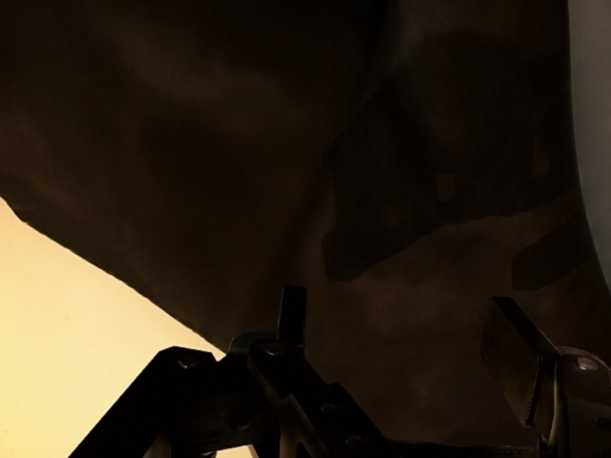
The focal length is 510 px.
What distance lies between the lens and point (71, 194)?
0.527 feet

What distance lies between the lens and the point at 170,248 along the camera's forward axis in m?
0.175

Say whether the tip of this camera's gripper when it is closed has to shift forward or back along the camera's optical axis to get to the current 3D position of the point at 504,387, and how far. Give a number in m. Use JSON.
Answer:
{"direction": "back", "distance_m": 0.023}

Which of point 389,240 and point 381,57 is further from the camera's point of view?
point 389,240

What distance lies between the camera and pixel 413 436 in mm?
244

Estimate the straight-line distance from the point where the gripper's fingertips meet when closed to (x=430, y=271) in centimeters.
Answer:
2.3

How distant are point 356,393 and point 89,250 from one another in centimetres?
12.7

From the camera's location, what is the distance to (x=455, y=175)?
15.5 cm

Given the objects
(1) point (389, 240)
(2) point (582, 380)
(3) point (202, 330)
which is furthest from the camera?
(3) point (202, 330)

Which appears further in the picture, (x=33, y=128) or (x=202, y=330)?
(x=202, y=330)

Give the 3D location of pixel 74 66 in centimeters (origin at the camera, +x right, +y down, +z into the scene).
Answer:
(-6.0, -4.2, 13.3)

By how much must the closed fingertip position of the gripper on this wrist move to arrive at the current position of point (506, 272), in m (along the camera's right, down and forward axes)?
(0.041, -0.013, 0.009)

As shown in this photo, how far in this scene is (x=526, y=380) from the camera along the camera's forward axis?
133 mm

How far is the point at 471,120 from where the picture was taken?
0.143 meters

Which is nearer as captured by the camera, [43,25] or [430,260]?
[43,25]

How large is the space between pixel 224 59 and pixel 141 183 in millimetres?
48

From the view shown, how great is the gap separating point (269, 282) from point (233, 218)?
0.032 metres

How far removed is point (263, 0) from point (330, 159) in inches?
1.93

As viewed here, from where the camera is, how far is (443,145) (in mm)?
148

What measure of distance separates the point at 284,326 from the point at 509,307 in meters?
0.068

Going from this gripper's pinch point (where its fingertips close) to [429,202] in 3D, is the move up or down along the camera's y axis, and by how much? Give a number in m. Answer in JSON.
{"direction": "up", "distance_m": 0.036}

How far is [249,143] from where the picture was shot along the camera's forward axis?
148 millimetres

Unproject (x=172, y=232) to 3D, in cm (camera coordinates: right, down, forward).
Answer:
(-4.4, 0.1, 17.0)

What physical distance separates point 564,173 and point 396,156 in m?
0.053

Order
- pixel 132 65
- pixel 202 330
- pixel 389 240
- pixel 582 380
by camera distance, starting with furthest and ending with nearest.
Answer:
pixel 202 330
pixel 389 240
pixel 132 65
pixel 582 380

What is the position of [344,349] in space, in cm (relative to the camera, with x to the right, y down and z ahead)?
(1.5, 4.8, 20.6)

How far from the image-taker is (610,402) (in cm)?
10.5
